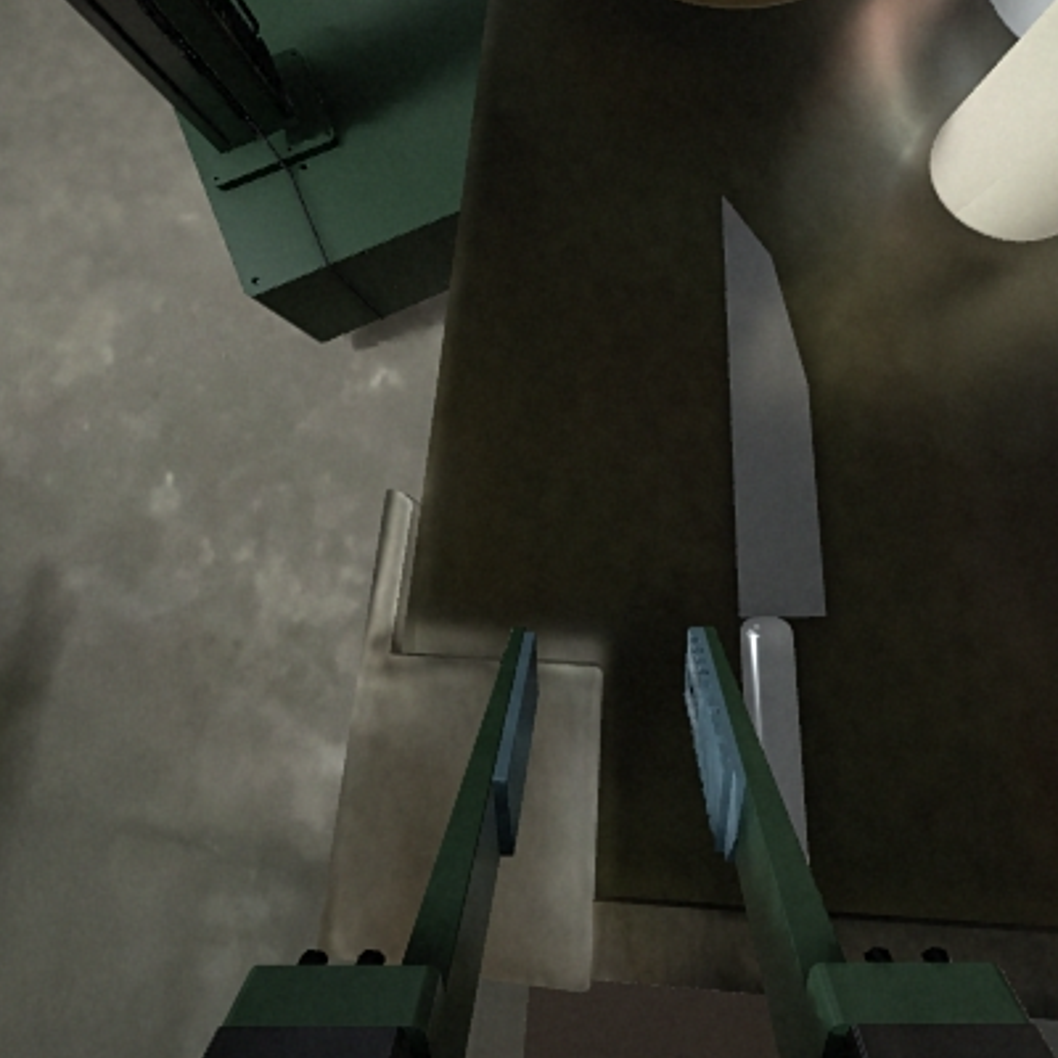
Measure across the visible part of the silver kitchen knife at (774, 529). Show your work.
Actual size ≈ 3.4 cm
Edges: (735, 531), (819, 528)
Size in pixels = √((819 − 735)² + (531 − 528)²) = 84 px
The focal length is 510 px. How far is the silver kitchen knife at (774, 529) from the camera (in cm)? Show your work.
Distance = focal length × actual size / size in pixels = 510 × 3.4 / 84 = 20.6 cm
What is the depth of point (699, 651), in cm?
13.8
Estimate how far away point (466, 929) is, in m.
0.083
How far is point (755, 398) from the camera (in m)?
0.218
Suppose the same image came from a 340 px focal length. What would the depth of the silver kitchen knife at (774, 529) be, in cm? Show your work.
Distance = focal length × actual size / size in pixels = 340 × 3.4 / 84 = 13.8 cm
